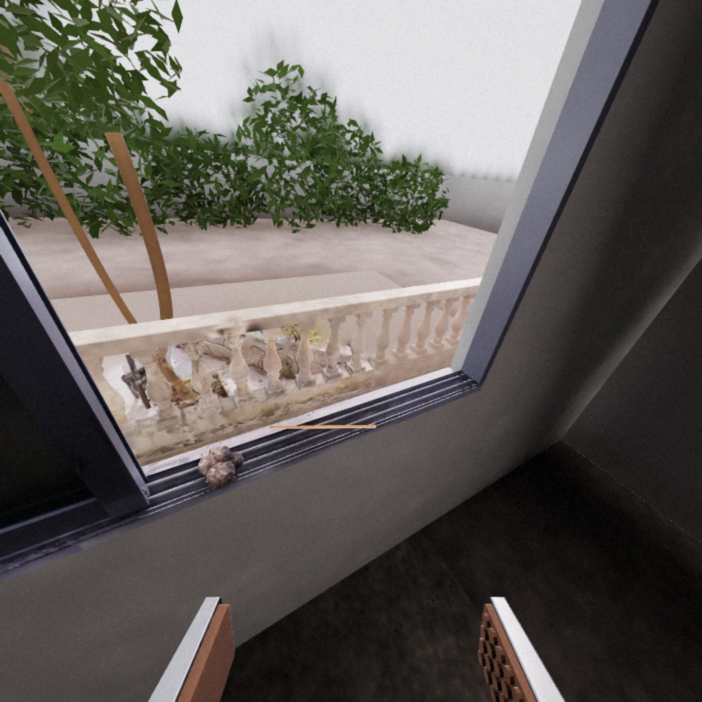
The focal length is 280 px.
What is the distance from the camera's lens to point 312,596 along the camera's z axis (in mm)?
1210

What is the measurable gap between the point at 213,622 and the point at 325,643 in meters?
1.51

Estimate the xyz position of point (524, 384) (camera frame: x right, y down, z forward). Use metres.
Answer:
(0.680, 0.131, 1.101)

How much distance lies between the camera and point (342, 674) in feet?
3.47

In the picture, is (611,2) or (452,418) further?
(452,418)

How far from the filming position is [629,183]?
2.303 feet

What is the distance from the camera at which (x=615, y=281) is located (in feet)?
3.29

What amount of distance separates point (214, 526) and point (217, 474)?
0.17 meters

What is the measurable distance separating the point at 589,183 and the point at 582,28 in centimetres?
27.4

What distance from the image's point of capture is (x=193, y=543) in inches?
24.13

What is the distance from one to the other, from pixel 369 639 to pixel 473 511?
2.719 feet

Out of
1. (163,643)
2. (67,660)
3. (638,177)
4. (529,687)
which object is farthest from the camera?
(163,643)

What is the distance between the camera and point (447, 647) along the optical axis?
114.1cm

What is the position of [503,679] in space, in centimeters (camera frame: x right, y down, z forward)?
(4.0, 8.6, 7.3)

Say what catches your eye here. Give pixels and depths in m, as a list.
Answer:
- grey window track (432,394): 0.845 m
- sliding window panel (54,313): 0.350 m

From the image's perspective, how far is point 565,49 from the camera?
22.39 inches

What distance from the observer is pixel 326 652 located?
1.10m

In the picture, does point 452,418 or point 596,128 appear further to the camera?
point 452,418
